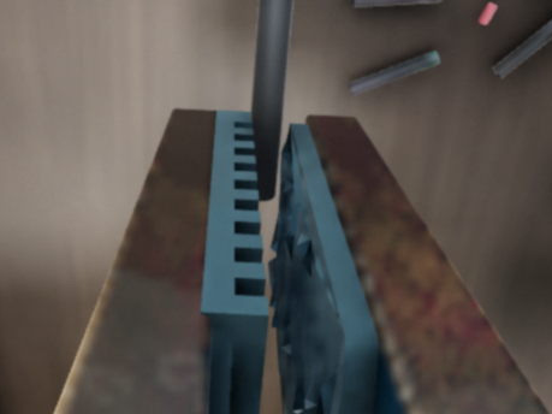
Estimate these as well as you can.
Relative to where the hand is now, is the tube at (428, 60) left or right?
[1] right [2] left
1
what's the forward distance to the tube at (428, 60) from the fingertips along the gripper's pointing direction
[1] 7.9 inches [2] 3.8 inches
2
